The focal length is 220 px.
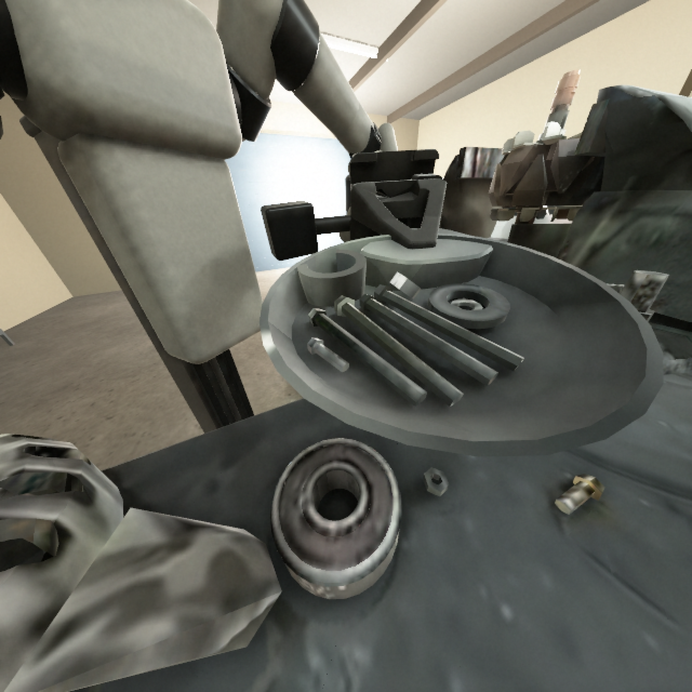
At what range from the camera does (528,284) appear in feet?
0.338

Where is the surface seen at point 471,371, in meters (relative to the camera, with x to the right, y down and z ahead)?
(0.039, 0.008, 0.068)

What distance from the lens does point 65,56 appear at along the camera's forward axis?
17.5cm

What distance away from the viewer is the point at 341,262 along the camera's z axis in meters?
0.117

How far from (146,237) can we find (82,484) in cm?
30.5

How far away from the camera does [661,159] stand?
0.141 m

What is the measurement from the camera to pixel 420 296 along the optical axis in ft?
0.369

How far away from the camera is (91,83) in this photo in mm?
187

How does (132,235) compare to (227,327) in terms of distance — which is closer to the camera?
(132,235)

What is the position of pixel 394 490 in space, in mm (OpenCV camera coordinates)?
(18, 53, 80)

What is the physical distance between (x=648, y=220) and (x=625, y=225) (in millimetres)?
10

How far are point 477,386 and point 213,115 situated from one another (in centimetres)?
41.3

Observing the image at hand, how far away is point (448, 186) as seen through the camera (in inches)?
10.64

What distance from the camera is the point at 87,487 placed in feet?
0.214

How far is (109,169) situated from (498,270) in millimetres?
370

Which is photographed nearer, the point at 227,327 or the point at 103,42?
the point at 103,42

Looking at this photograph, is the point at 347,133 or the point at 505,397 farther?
the point at 347,133
